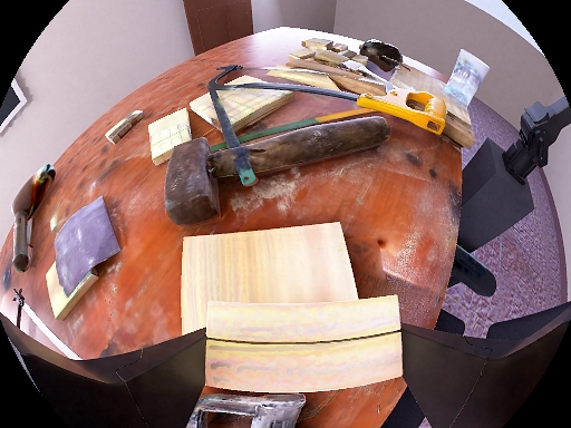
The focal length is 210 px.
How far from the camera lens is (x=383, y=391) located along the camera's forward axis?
11.5 cm

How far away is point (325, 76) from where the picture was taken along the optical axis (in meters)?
0.32

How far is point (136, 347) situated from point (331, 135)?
28.3cm

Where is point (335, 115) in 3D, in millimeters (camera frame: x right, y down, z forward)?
(72, -142, 274)

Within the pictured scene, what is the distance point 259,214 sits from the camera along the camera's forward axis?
0.20 m

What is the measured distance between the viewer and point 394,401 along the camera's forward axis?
10.8cm

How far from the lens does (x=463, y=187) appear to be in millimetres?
373

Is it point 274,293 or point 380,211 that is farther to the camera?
point 380,211

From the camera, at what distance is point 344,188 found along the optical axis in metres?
0.21

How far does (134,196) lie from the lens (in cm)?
21.3

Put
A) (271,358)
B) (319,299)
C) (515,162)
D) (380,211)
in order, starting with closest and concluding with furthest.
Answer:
(271,358) < (319,299) < (380,211) < (515,162)

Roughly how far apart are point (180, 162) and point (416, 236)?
0.24 m

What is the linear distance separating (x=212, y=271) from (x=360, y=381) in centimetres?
12.9

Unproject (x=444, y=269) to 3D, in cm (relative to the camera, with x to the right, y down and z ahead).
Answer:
(16.2, 5.6, 16.6)

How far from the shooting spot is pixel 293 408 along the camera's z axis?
97mm

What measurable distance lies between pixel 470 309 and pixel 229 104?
1.53 meters
